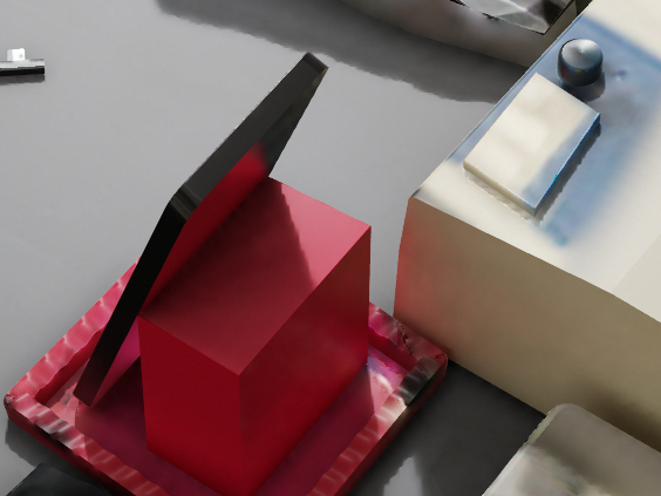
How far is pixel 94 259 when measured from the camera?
1.154m

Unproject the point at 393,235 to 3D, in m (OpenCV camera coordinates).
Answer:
(0.023, -0.005, 1.162)

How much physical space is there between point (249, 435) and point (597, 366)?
0.401 feet

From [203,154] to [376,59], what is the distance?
82mm

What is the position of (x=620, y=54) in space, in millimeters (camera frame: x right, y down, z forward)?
(103, -69, 1100)

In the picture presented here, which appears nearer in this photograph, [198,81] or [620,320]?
[620,320]

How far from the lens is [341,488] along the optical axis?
3.551 ft

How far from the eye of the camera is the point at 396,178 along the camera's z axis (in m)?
1.178

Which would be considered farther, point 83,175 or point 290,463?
point 83,175

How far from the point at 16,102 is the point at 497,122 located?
217 mm

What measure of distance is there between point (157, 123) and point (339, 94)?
2.81 inches

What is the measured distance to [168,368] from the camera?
1.048 m

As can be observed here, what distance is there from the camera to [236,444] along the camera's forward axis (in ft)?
3.464

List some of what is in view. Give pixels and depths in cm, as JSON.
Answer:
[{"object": "black phone", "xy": [229, 164], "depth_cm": 97.8}, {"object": "red box", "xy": [300, 284], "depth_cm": 104.3}]

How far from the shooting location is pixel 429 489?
109.5cm

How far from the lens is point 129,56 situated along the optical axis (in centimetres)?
121.3

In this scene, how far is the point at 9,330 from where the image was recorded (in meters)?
1.135

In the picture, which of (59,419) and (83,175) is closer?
(59,419)
